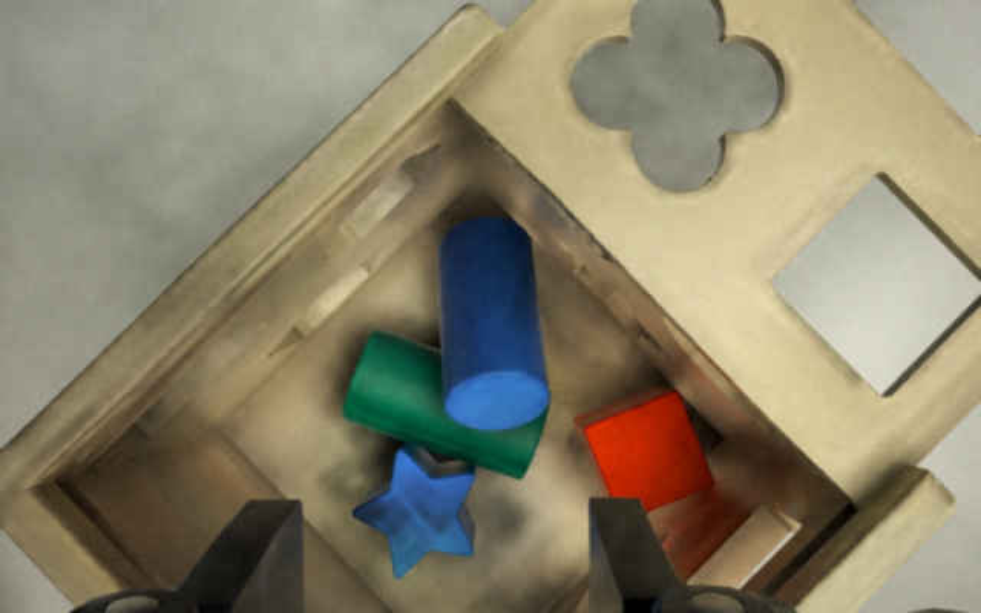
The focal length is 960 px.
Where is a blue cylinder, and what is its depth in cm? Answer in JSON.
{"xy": [492, 345], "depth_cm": 27.0}
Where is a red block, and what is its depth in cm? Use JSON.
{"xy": [621, 446], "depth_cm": 28.2}
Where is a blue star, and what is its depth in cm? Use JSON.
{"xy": [413, 503], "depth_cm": 28.1}
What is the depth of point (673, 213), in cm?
20.0
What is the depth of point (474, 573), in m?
0.319
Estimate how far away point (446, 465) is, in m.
0.311
